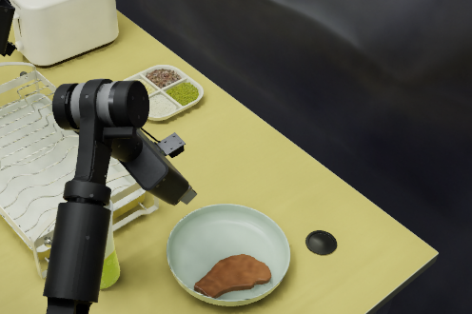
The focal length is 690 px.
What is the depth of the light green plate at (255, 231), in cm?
113.5
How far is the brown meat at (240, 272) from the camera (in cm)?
114.7
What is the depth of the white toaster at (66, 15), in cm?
153.1
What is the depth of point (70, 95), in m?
0.798
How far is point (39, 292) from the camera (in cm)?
109.4
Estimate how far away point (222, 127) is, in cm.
140.3
